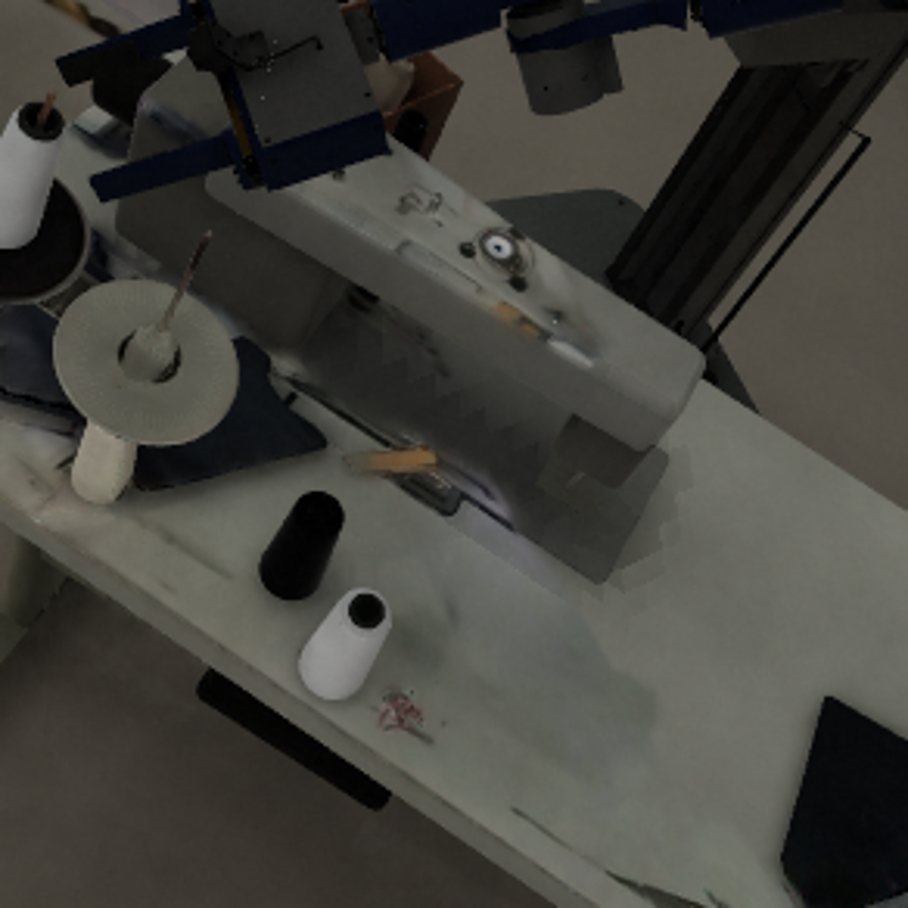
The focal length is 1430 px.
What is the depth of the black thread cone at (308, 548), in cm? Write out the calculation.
Actual span ≈ 5.0 cm
Edges: (276, 529), (329, 561)
Apparent span = √((329 − 276)² + (561 − 529)²) = 62 px
Distance = focal length × actual span / apparent span = 1430 × 5.0 / 62 = 115.3 cm
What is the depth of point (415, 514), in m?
1.286
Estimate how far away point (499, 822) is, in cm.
114.0
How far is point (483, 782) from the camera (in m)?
1.156
